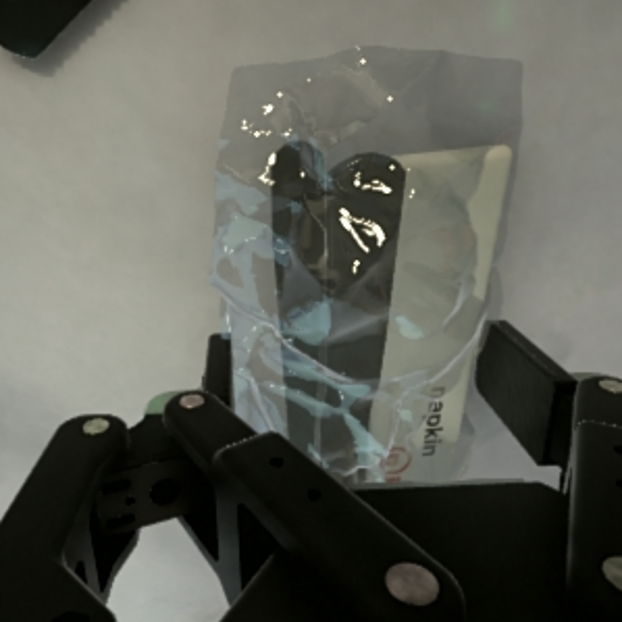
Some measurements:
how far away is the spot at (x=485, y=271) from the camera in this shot Around 0.143 m.
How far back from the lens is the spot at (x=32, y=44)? Around 0.115 m.
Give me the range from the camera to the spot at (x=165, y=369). Around 0.182 m.
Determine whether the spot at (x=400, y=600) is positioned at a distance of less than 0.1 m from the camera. Yes.
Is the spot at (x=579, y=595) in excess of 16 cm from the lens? No.
